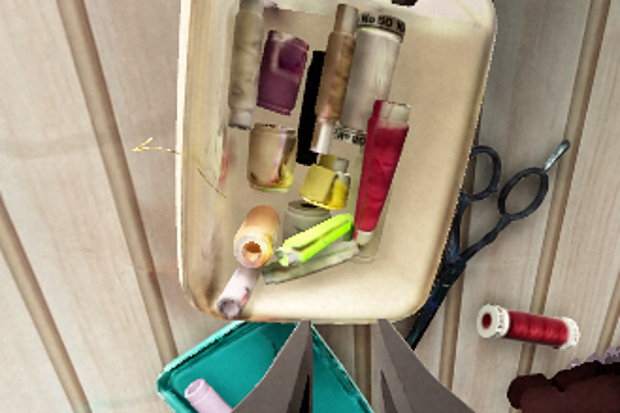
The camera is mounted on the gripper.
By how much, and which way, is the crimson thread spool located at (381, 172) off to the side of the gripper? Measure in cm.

1.7 centimetres to the right

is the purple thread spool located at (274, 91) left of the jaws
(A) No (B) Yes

(B)

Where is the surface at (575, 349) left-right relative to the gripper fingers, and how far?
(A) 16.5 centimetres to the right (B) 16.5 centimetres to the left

(A)

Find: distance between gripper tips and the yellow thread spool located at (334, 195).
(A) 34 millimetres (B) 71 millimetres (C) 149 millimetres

(B)

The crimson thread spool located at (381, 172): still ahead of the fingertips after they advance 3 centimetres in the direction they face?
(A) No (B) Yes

(B)

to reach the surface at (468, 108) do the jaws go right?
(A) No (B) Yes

(B)

